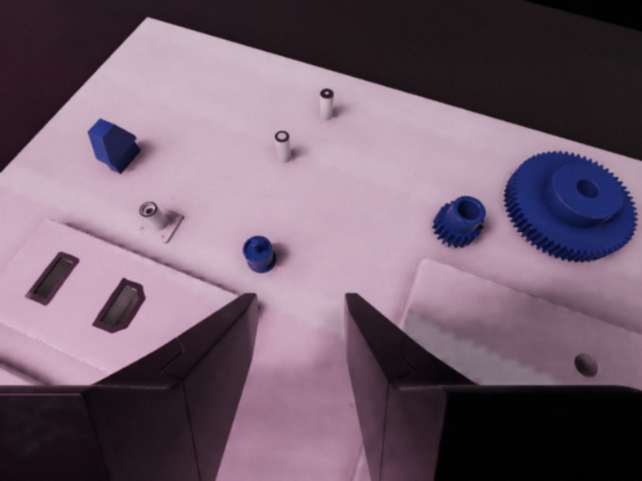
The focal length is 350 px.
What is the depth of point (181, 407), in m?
0.07
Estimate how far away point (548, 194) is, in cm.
17.7
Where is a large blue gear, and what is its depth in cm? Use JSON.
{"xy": [590, 217], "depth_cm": 16.6}
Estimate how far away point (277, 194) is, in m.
0.19
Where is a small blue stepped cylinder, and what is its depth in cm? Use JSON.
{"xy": [259, 248], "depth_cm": 16.2}
